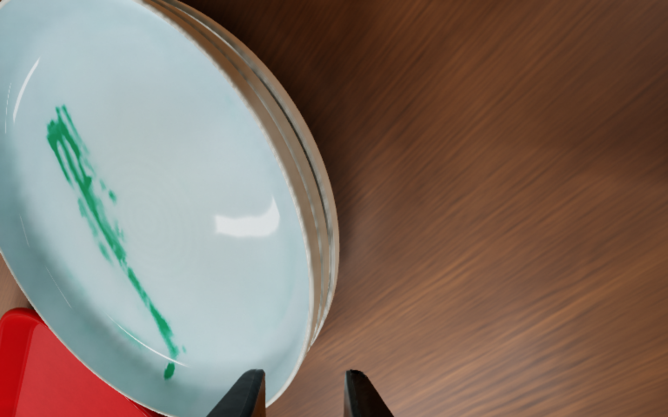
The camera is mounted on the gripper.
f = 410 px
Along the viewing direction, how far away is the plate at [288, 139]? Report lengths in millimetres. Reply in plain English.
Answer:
The depth is 126 mm.
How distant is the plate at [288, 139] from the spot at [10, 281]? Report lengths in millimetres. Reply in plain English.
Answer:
284 mm
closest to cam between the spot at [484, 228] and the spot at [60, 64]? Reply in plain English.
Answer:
The spot at [484, 228] is closer to the camera.
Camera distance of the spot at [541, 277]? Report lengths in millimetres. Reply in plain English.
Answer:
Somewhere near 145 mm.
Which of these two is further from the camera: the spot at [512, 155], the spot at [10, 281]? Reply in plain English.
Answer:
The spot at [10, 281].
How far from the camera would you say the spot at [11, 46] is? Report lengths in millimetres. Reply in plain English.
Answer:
About 166 mm from the camera.
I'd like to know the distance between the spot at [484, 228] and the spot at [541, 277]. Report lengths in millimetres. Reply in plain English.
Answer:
Close to 26 mm.
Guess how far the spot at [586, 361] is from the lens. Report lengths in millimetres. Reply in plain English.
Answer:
I'd estimate 149 mm.
